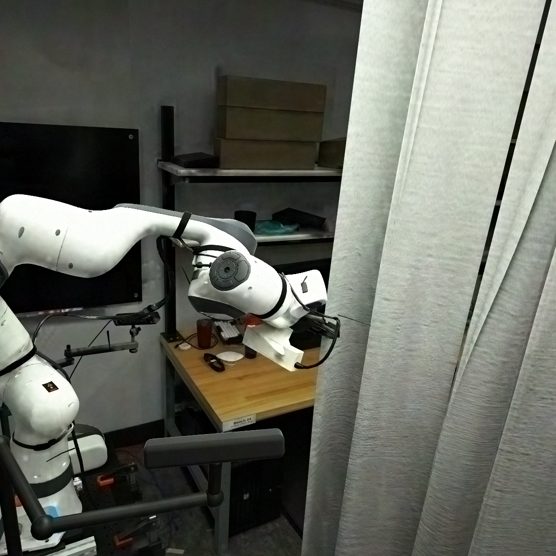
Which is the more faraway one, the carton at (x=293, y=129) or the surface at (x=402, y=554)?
It would be the carton at (x=293, y=129).
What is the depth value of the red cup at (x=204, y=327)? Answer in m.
The camera is 2.56 meters from the red cup at (x=204, y=327).
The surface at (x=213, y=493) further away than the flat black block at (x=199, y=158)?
No
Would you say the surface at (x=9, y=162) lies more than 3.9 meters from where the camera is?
No
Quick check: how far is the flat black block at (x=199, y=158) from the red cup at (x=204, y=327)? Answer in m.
Roughly 0.87 meters in a straight line.
